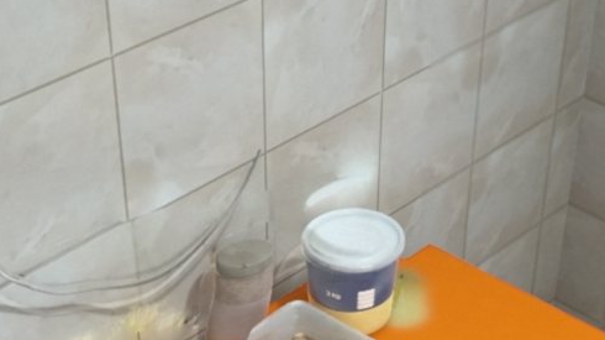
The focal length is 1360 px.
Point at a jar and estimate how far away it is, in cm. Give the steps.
Location: (237, 270)
Opposite edges: (213, 289), (270, 297)
Apparent span = sqrt((270 - 213)^2 + (297 - 289)^2) = 58 px
Physical span: about 10.2 cm
Depth = focal length * physical span / apparent span = 1360 * 10.2 / 58 = 239.2 cm
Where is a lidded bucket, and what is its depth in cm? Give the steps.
Location: (361, 278)
Opposite edges: (306, 259), (396, 278)
Apparent span = sqrt((396 - 306)^2 + (278 - 259)^2) = 92 px
Physical span: about 17.0 cm
Depth = focal length * physical span / apparent span = 1360 * 17.0 / 92 = 251.3 cm
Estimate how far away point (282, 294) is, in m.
2.606
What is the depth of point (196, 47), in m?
2.132
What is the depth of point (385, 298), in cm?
244.1
